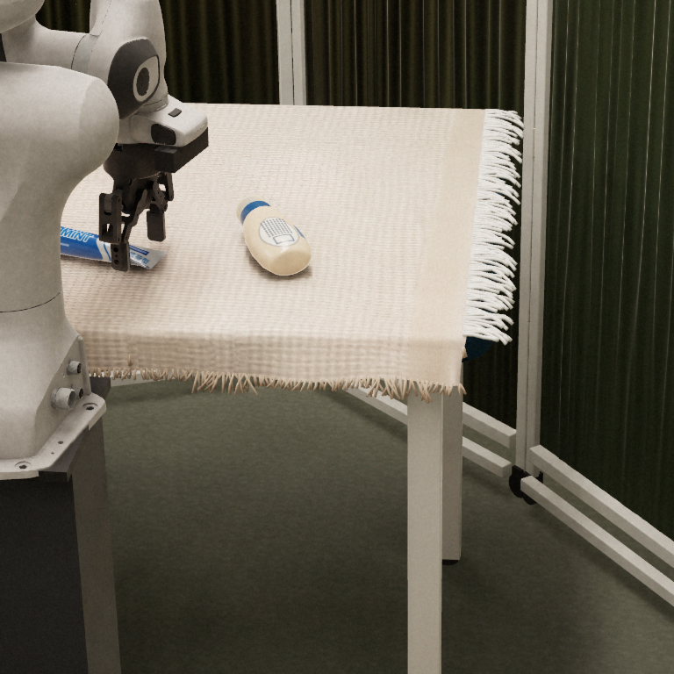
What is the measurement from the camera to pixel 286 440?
375.9 centimetres

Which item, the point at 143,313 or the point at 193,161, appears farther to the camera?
the point at 193,161

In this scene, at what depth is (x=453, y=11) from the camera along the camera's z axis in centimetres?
335.3

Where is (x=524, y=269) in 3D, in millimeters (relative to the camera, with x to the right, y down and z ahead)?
(287, -103, 3398)

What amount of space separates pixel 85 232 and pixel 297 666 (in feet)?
2.62

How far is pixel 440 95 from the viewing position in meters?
3.43

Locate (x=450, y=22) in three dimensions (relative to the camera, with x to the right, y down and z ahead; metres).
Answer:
(0.172, -0.477, 3.369)

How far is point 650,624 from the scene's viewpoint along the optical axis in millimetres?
3262

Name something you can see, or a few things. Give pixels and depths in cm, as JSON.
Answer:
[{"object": "cream bottle", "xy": [270, 247], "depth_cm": 265.4}]

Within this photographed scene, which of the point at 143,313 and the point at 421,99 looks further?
the point at 421,99

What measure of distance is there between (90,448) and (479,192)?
0.71m

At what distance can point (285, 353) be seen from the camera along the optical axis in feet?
8.34

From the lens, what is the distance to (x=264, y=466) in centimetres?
368.3

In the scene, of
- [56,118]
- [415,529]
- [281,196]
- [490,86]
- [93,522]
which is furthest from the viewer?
[490,86]

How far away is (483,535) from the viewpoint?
11.428 feet

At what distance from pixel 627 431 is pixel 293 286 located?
0.82 metres

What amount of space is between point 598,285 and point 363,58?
1.919 feet

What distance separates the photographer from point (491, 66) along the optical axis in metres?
3.33
